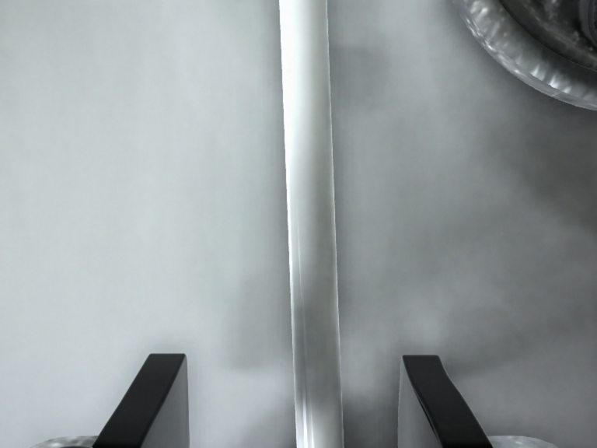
The point at column 554, row 11 is the target. How far do I shift sideways and vertically to align? Reply in plain English.
5.2 cm to the right and 7.7 cm up, roughly.

How much reach is still needed along the approach axis to get level with the point at column 489, row 397? Reply in plain English.
1.7 cm in the pointing direction.

does the gripper need to shift left to line up with the point at column 489, row 397
no

Tell me how to nudge the arm so it's aiming right at the point at column 549, row 319. Reply in plain English.
Adjust 5.8 cm to the right and 1.0 cm up.

